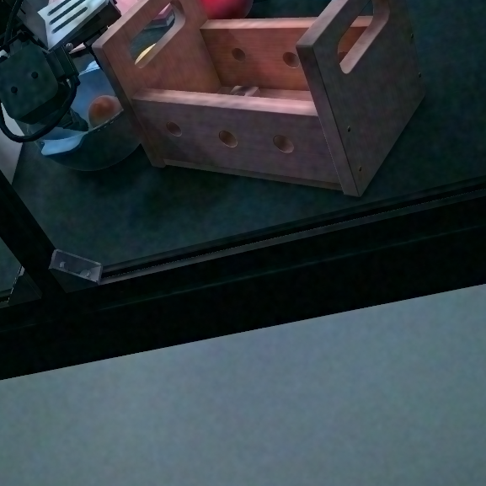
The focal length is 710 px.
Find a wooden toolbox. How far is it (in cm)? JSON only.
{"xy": [343, 105], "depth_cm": 47.6}
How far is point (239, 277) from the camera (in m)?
0.505
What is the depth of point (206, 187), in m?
0.594
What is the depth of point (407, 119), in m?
0.554
